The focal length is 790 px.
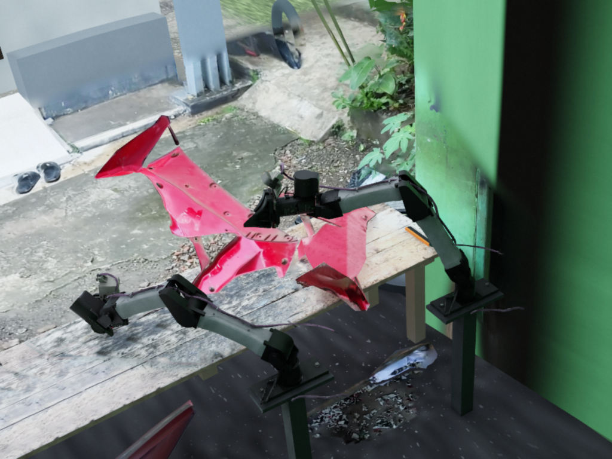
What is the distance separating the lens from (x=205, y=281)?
7.767 feet

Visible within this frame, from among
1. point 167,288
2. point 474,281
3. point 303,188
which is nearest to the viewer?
point 167,288

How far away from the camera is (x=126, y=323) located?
7.846ft

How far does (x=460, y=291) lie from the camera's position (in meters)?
2.385

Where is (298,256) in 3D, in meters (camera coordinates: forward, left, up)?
(2.684, 0.025, -0.093)

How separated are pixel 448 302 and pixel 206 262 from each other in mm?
744

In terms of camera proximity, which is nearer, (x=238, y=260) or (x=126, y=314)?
(x=126, y=314)

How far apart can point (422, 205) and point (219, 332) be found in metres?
0.664

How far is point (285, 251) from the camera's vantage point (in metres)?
2.365

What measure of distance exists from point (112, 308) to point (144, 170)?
39.8 cm

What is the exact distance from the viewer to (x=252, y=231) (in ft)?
7.561

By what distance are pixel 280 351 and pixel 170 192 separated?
21.35 inches

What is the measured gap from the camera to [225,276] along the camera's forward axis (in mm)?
2376

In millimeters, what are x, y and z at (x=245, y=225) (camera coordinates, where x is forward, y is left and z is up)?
(2284, 176, 11)

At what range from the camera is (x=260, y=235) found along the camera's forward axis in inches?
91.17

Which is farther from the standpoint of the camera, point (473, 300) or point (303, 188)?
point (473, 300)

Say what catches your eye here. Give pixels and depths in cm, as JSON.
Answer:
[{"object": "red plastic fairing", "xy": [334, 267], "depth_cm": 255.9}, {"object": "large red fairing panel", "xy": [186, 188], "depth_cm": 219.8}]

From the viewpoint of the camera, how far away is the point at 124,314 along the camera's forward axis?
7.208ft
